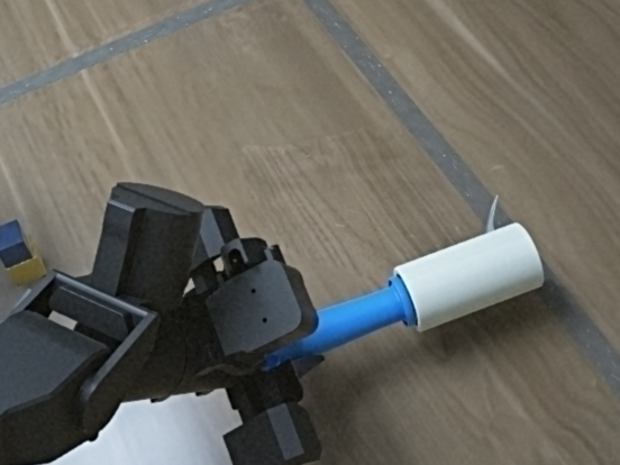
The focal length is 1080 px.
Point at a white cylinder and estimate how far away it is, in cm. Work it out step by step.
Location: (475, 273)
Endpoints: (407, 283), (528, 236)
Apparent size = sqrt((528 - 407)^2 + (283 - 236)^2) = 130 px
Actual size: about 9.4 cm
Depth = focal length * actual size / apparent size = 1080 * 9.4 / 130 = 78.1 cm
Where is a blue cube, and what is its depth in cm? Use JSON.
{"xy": [2, 238], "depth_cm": 89.4}
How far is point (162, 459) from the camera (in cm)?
80.2
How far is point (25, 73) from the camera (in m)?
1.095
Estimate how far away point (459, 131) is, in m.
0.950
